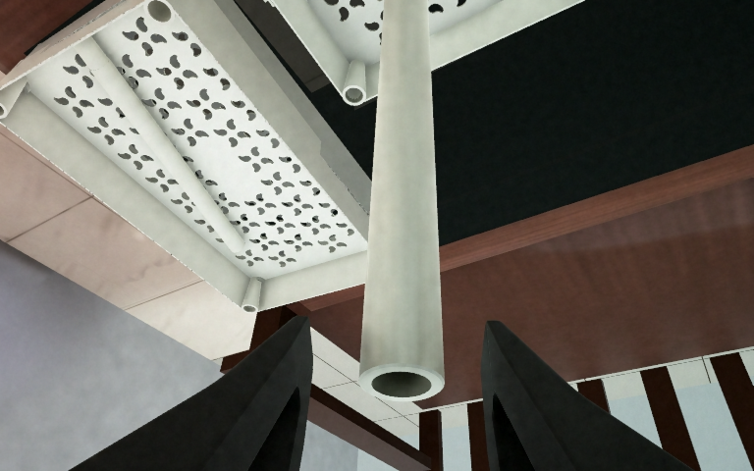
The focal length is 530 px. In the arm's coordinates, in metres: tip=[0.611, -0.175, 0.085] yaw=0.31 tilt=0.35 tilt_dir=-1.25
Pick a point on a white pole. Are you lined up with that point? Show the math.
White pole: at (393, 253)
Spot straight below the gripper: (400, 133)
Offset right in the image ≈ -0.001 m
Offset up in the image ≈ 0.012 m (as if seen from straight overhead; perspective puts the point's pixel below the landing spot)
Image right, in the arm's axes = (cos(yaw), sin(yaw)) = (cos(0.31), sin(0.31)) = (0.952, 0.305)
Image up, in the arm's axes = (-sin(yaw), cos(yaw)) = (-0.305, 0.952)
Move = offset right × image right + offset up × image up = -0.001 × (0.952, 0.305) + 0.012 × (-0.305, 0.952) = (-0.005, 0.011) m
New position = tip + move = (0.611, -0.175) + (-0.005, 0.011) = (0.606, -0.164) m
Length of the move = √((-0.005)² + 0.011²) = 0.012 m
Lined up (within 0.02 m)? 0.012 < 0.02, so yes
